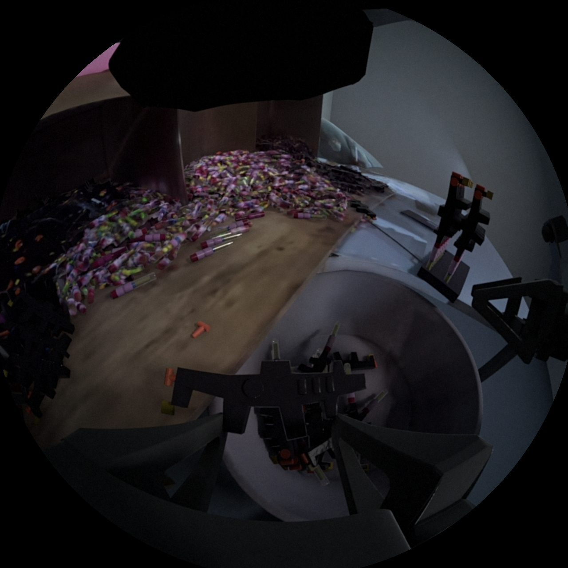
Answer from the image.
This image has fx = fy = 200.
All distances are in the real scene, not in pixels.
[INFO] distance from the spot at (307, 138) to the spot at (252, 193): 77.6 cm
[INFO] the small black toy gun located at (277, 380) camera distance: 9.3 cm
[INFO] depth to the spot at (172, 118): 25.5 cm
